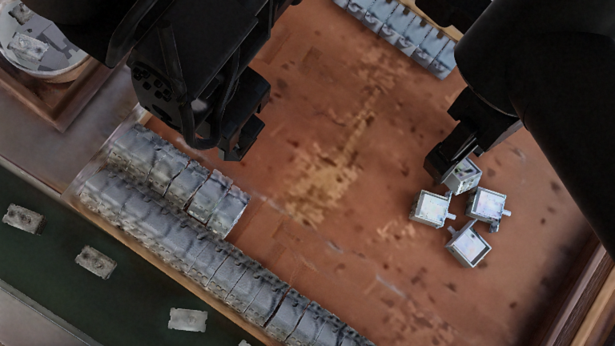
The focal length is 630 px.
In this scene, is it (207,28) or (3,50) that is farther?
(3,50)

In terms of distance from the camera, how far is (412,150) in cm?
70.3

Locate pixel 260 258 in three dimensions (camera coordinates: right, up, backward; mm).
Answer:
(-49, -90, -662)

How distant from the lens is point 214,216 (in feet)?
2.057

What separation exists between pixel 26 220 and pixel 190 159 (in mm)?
204

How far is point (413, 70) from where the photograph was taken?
72.2cm

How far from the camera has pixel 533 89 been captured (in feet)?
1.272

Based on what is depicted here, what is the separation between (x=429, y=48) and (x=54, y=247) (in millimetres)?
492

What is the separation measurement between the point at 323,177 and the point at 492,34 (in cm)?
30.7

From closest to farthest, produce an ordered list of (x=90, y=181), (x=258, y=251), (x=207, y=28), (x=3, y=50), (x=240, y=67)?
(x=207, y=28)
(x=240, y=67)
(x=90, y=181)
(x=258, y=251)
(x=3, y=50)

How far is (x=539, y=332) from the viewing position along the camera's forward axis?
26.15 inches

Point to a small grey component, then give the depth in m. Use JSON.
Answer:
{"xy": [38, 221], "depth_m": 0.715}

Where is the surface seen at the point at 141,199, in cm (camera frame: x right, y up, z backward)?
(-16.7, -2.6, -63.1)

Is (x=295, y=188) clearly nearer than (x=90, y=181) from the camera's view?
No

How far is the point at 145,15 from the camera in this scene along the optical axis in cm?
33.9

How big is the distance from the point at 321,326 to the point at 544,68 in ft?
1.148

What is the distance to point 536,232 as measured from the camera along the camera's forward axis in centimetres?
70.1

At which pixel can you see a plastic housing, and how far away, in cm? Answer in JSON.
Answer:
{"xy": [436, 46], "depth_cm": 69.8}

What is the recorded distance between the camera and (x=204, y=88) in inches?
13.60
